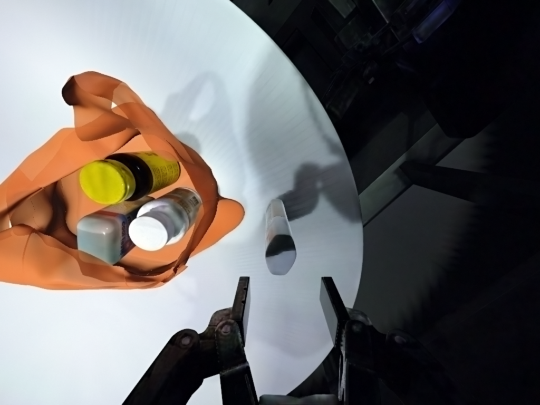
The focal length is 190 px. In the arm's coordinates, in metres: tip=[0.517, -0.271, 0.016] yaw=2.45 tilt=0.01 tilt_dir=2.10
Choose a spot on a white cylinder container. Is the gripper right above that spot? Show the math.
White cylinder container: pixel (272, 211)
Where the gripper would land: (281, 254)
Offset right in the image ≈ -0.007 m
Offset up in the image ≈ 0.021 m
Image right, in the arm's axes = (cos(yaw), sin(yaw)) = (cos(2.45), sin(2.45)) = (-0.770, 0.638)
Image up, in the arm's axes = (-sin(yaw), cos(yaw)) = (-0.638, -0.770)
Move = offset right * image right + offset up * image up = -0.007 * (-0.770, 0.638) + 0.021 * (-0.638, -0.770) = (-0.008, -0.021) m
Goal = tip + move = (0.517, -0.271) + (-0.008, -0.021) = (0.509, -0.292) m
Length of the move = sqrt((-0.008)^2 + (-0.021)^2) = 0.022 m
Lined up (within 0.02 m)? 0.022 >= 0.02, so no
